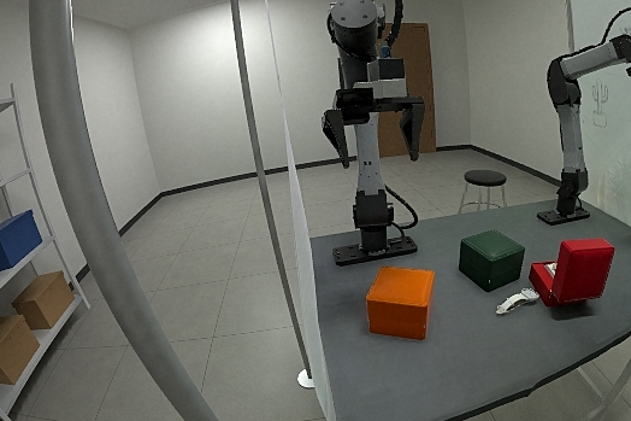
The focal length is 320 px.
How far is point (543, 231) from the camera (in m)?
0.771
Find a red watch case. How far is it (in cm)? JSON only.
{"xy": [571, 273], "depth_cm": 43.3}
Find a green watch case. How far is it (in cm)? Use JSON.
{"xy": [487, 258], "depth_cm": 55.8}
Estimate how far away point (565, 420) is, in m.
0.909
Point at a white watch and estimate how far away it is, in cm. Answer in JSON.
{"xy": [511, 303], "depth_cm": 51.7}
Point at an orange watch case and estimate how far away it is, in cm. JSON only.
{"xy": [410, 319], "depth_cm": 48.5}
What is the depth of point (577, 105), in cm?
67.3
